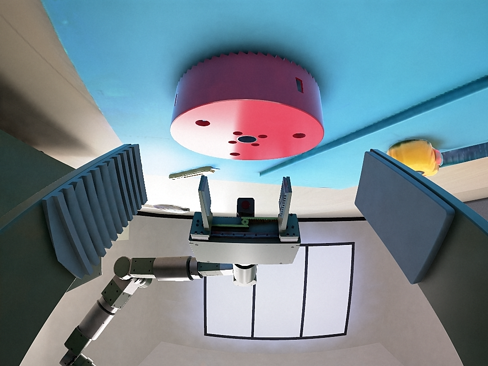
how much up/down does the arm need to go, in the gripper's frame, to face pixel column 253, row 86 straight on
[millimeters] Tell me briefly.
Offset is 32 mm up.
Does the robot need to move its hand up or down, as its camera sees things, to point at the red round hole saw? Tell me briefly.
Move up in the image.
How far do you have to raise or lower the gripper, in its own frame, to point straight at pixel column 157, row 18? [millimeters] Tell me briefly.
You'd move 72 mm up.
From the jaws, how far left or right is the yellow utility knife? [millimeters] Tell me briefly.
For the yellow utility knife: 93 mm left.
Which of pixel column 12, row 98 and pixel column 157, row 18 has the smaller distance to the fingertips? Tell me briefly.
Pixel column 157, row 18 is the nearer one.
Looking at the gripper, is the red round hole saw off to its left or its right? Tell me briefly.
I'd say left.
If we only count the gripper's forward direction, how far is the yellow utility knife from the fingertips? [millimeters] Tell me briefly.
About 296 mm, forward only.
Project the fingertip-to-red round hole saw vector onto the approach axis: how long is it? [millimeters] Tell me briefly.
Looks like 46 mm.
